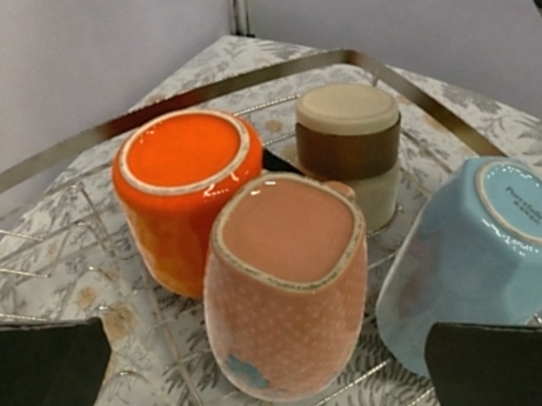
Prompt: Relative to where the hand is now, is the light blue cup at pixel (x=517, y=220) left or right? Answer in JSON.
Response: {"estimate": "right"}

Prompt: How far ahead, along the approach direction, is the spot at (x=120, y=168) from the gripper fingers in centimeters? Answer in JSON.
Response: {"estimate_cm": 10.3}

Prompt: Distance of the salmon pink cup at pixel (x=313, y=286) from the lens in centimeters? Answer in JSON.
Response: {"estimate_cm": 11.0}

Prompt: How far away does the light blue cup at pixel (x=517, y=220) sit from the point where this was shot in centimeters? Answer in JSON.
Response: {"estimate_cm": 11.7}

